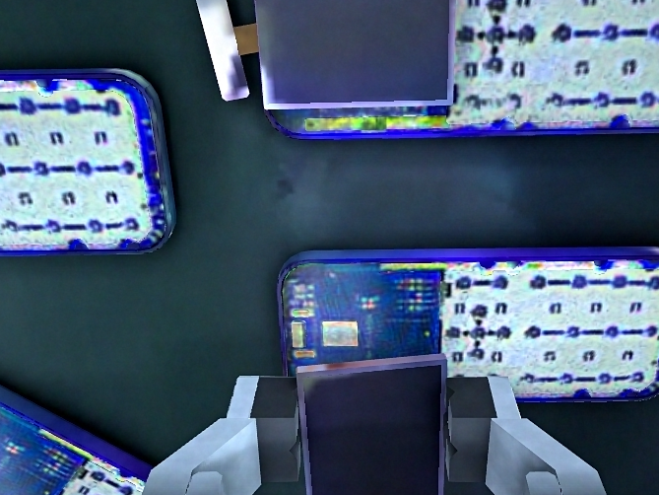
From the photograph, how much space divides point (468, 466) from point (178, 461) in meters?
0.061

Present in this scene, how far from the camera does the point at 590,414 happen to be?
0.739 feet

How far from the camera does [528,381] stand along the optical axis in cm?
21.0

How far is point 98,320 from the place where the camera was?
219 mm

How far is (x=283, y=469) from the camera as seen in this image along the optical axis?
15.9 centimetres

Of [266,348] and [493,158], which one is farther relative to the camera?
[266,348]

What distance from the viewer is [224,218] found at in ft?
0.662

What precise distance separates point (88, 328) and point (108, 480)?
0.052 meters

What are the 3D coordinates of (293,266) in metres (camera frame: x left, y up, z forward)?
(0.010, -0.005, 0.197)

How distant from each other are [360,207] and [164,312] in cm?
6.7

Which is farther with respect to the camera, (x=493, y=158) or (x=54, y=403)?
(x=54, y=403)

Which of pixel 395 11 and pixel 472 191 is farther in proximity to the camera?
pixel 472 191

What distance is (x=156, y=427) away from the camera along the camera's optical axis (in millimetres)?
235

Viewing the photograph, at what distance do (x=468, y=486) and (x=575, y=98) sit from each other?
5.34 inches

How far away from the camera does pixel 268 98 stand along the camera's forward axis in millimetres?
174

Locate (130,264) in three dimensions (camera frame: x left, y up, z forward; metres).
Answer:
(0.057, -0.005, 0.210)

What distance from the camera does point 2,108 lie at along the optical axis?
182mm
